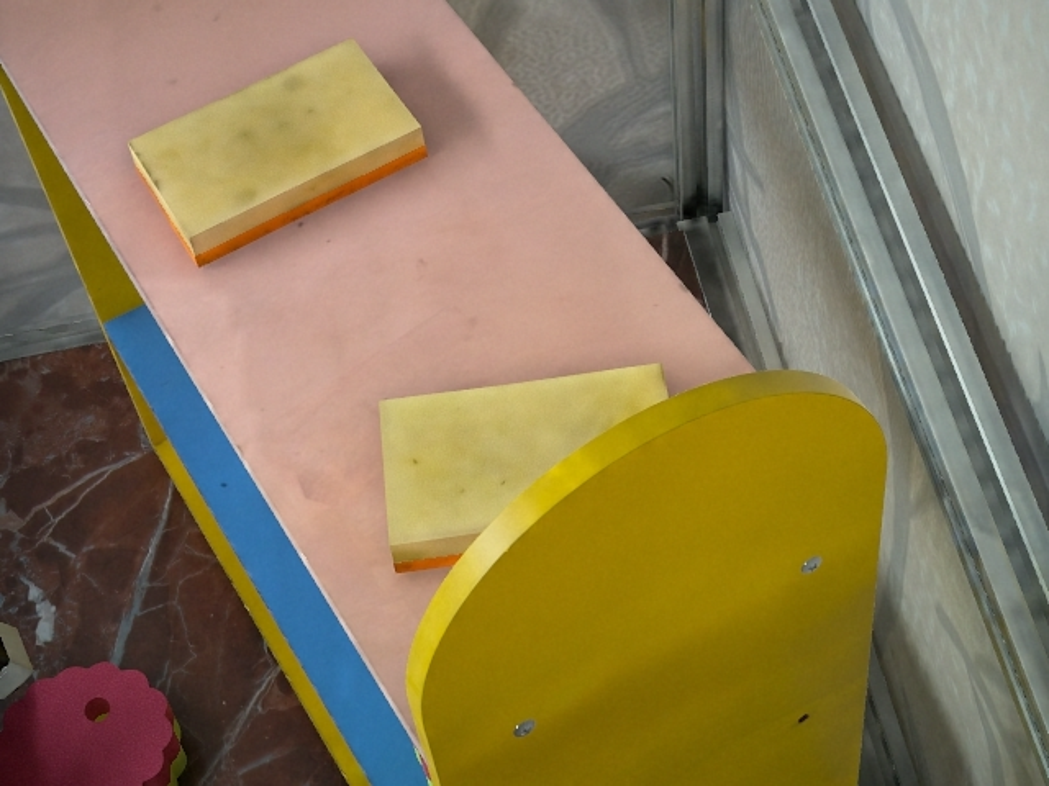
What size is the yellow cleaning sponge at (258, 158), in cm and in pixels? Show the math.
Actual size ≈ 11.9 cm
Opposite edges: (158, 207), (394, 92)
Size in the image = √((394 − 158)² + (207 − 92)²) = 263 px
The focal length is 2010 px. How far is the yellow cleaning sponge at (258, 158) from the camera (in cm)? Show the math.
Depth = focal length × actual size / size in the image = 2010 × 11.9 / 263 = 90.9 cm
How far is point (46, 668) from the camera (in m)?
1.25
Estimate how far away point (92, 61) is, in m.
0.97
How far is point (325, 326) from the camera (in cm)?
86.3
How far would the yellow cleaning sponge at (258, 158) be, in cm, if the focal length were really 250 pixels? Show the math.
Depth = focal length × actual size / size in the image = 250 × 11.9 / 263 = 11.3 cm
